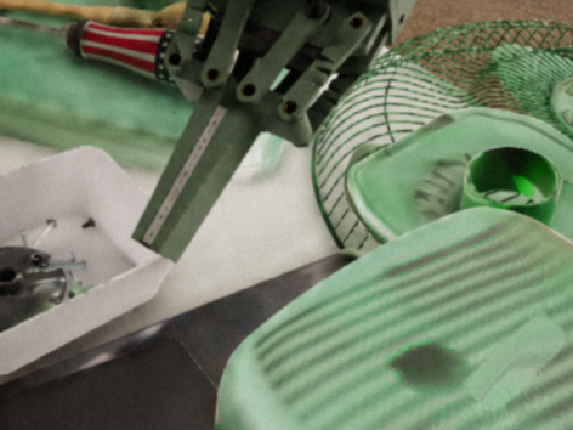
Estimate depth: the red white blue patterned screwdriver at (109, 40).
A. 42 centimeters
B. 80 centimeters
A
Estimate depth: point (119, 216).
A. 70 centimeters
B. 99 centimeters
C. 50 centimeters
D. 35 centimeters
D
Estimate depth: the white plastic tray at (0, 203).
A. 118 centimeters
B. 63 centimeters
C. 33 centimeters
C
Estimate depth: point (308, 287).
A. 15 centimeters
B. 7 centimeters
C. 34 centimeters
C
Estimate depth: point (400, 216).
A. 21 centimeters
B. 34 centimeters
B
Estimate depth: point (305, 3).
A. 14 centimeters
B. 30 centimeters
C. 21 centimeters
B
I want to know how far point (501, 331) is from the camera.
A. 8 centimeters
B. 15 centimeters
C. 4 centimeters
B
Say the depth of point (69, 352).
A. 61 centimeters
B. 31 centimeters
B
